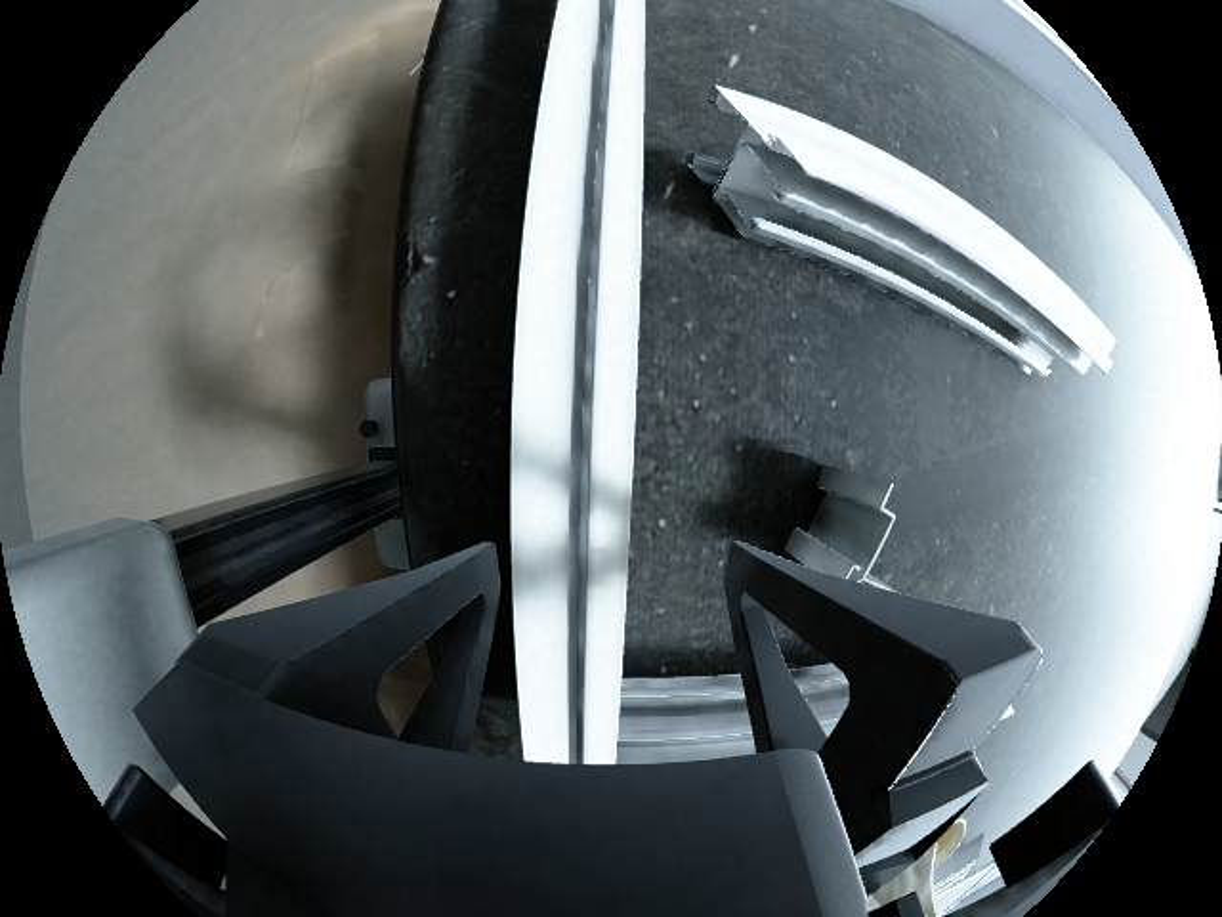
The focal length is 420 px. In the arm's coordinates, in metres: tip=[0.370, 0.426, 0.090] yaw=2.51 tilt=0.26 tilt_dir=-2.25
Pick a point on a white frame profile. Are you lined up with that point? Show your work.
White frame profile: pixel (556, 404)
Spot straight below the gripper: (611, 544)
Error right in the picture ≈ -0.017 m
Error up in the picture ≈ 0.042 m
Picture right, in the arm's axes = (cos(yaw), sin(yaw)) = (cos(2.51), sin(2.51)) = (-0.807, 0.590)
Picture up, in the arm's axes = (-sin(yaw), cos(yaw)) = (-0.590, -0.807)
Move = error right × picture right + error up × picture up = -0.017 × (-0.807, 0.590) + 0.042 × (-0.590, -0.807) = (-0.011, -0.044) m
Goal = tip + move = (0.370, 0.426) + (-0.011, -0.044) = (0.359, 0.382) m
Distance to move = √((-0.011)² + (-0.044)²) = 0.045 m
Lined up (within 0.02 m)? 0.045 ≥ 0.02, so no
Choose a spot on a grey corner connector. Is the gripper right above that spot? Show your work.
Grey corner connector: pixel (856, 507)
Spot straight below the gripper: (611, 544)
Error right in the picture ≈ 0.111 m
Error up in the picture ≈ -0.002 m
Picture right, in the arm's axes = (cos(yaw), sin(yaw)) = (cos(2.51), sin(2.51)) = (-0.807, 0.590)
Picture up, in the arm's axes = (-sin(yaw), cos(yaw)) = (-0.590, -0.807)
Move = error right × picture right + error up × picture up = 0.111 × (-0.807, 0.590) + (-0.002) × (-0.590, -0.807) = (-0.088, 0.067) m
Goal = tip + move = (0.370, 0.426) + (-0.088, 0.067) = (0.282, 0.493) m
Distance to move = √((-0.088)² + 0.067²) = 0.111 m
Lined up (within 0.02 m)? 0.111 ≥ 0.02, so no
